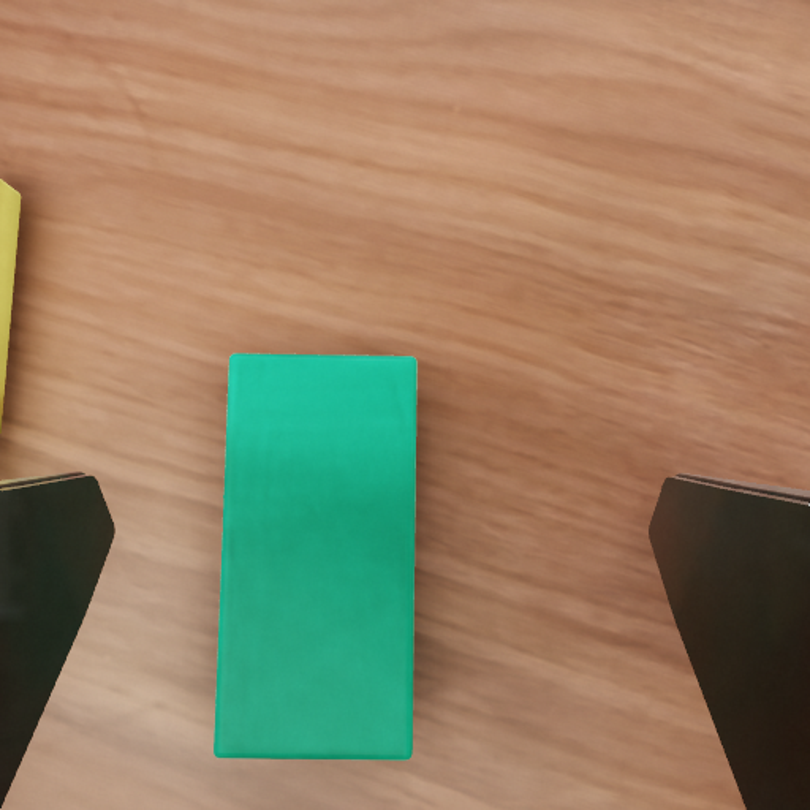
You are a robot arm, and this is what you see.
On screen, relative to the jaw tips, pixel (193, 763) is lower.
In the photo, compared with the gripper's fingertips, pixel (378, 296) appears higher.
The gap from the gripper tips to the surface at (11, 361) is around 8.7 cm.
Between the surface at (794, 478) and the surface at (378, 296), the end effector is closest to the surface at (378, 296).
